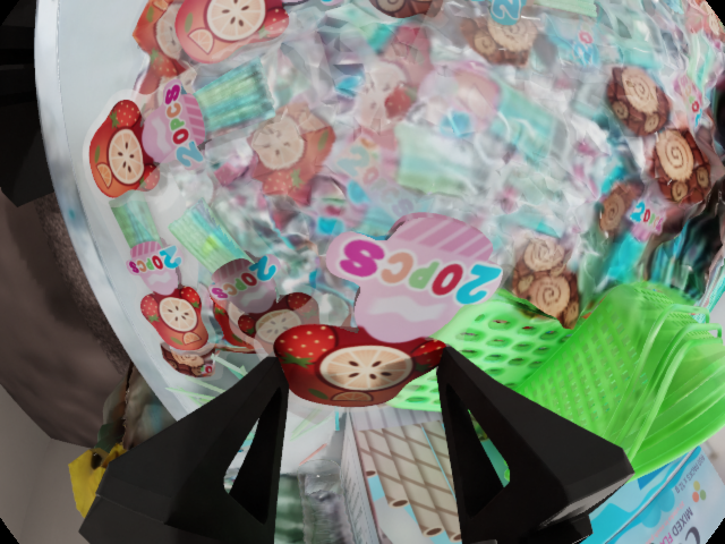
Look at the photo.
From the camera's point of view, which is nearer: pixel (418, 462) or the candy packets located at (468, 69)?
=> The candy packets located at (468, 69)
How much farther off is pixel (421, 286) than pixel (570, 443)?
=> 4 cm
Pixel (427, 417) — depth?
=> 29 cm
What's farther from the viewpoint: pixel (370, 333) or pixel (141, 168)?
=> Pixel (141, 168)
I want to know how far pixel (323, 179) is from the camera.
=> 15 cm
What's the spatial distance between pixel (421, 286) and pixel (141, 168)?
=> 17 cm
